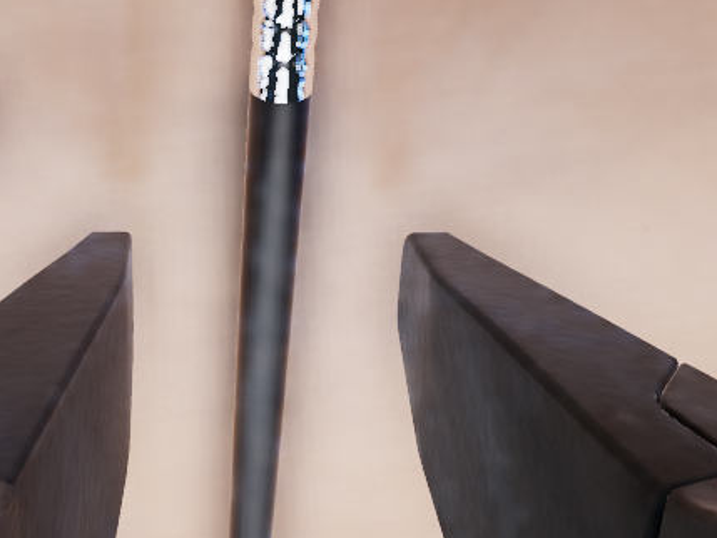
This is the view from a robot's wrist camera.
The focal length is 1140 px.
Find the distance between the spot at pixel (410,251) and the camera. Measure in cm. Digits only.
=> 11
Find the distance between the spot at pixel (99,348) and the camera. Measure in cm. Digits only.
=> 8
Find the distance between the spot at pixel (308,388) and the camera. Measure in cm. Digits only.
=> 14
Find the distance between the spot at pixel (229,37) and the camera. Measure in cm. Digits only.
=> 11
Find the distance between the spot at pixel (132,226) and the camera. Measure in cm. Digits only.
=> 12
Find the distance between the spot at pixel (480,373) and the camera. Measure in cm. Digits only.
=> 9
